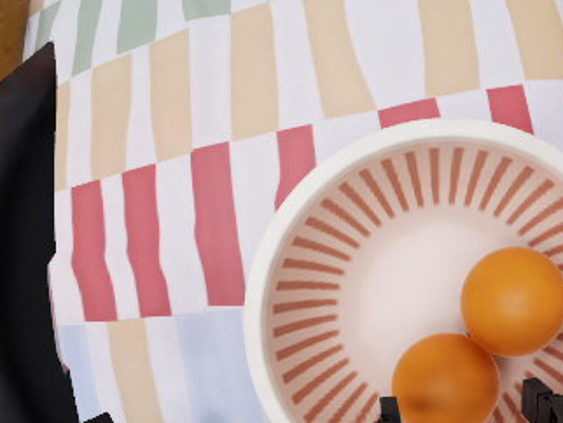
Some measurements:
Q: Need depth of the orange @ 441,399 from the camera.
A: 19.0 centimetres
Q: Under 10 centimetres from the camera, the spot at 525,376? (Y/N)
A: N
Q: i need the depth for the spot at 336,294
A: 26.7 centimetres
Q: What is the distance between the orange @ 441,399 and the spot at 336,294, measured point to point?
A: 9.6 centimetres
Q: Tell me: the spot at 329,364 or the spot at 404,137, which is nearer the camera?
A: the spot at 404,137
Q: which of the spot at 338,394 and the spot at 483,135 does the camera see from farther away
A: the spot at 338,394
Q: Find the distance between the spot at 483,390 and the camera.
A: 18.9 centimetres
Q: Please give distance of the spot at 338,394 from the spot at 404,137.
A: 15.1 centimetres
